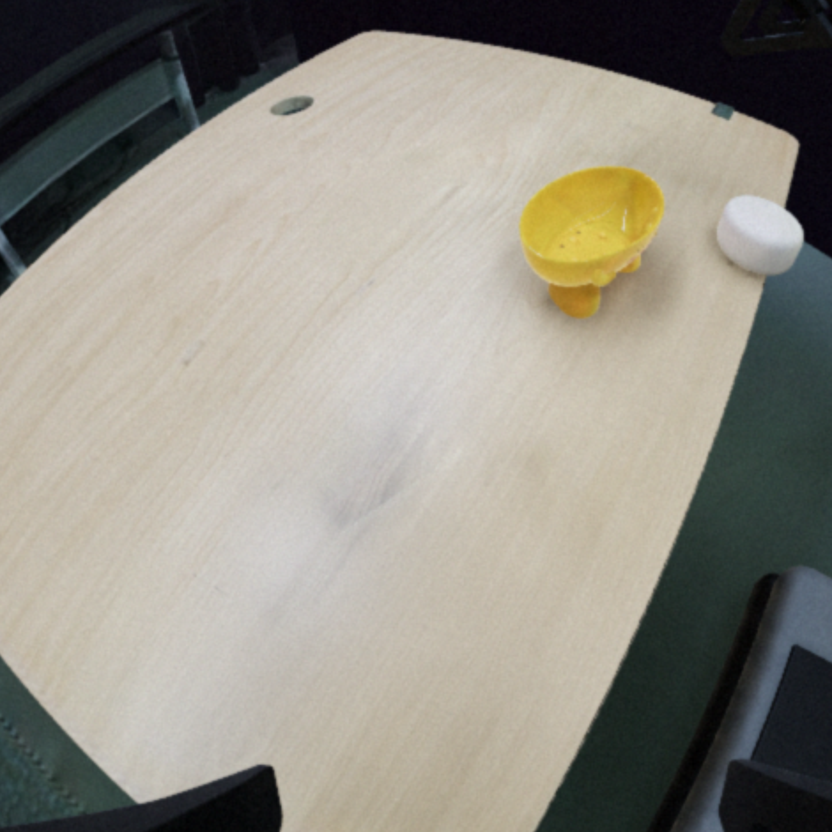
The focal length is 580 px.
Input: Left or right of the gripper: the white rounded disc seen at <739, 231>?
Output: right
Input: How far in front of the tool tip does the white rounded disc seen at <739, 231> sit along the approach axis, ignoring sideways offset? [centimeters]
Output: approx. 29.4 cm
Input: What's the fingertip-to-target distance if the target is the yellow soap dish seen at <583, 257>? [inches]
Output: approx. 13.4 in
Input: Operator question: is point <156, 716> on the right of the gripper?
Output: no
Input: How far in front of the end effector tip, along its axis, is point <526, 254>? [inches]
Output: approx. 9.6 in
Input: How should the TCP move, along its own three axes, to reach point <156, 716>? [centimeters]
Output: left: 16.6 cm / down: 7.3 cm / forward: 13.8 cm
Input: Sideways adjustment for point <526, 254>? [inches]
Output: right: 0.9 in
